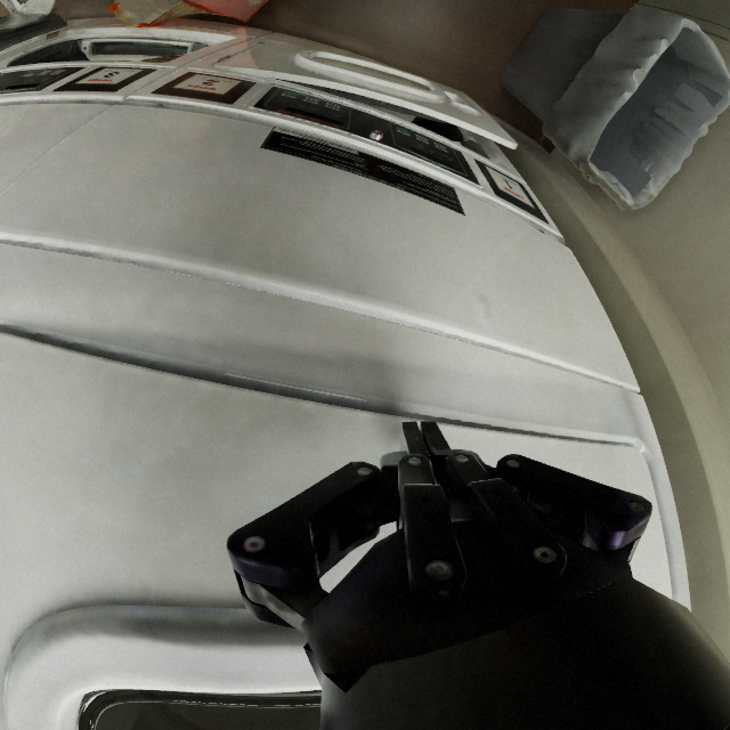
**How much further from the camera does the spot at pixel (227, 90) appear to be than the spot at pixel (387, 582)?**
About 30.1 centimeters.

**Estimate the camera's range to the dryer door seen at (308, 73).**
About 48.2 centimeters.

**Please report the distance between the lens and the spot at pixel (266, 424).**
About 16.1 centimeters.

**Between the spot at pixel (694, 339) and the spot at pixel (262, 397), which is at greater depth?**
The spot at pixel (694, 339).

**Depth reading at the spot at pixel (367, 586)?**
About 7.0 centimeters.

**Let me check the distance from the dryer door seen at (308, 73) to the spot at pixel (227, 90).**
About 19.5 centimeters.

